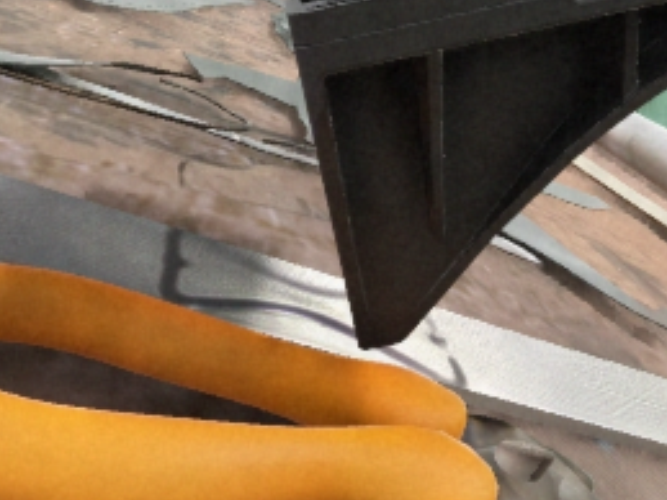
(1) Q: distance between the large forked gray offcut at 578,269 and the orange pliers at 83,472?
Solution: 30.0 centimetres.
(2) Is the separation between the large forked gray offcut at 578,269 and the camera under 24 centimetres? Reply YES or NO.
Solution: NO.
(3) The surface at 451,367 and the surface at 227,331: distance?
Solution: 8.3 centimetres.
(4) How far off is the orange pliers at 83,472 from whoever took this picture?
Solution: 9.8 centimetres.
(5) The surface at 451,367 or the surface at 227,331, farther from camera?
Solution: The surface at 451,367.
(6) What is the distance between the camera and the surface at 580,47?
Solution: 13.4 centimetres.
(7) Tell me the distance from the viewpoint to the surface at 168,42.
Solution: 48.4 centimetres.
(8) What is the direct line distance between the surface at 493,336 and the surface at 276,125?
Solution: 22.0 centimetres.
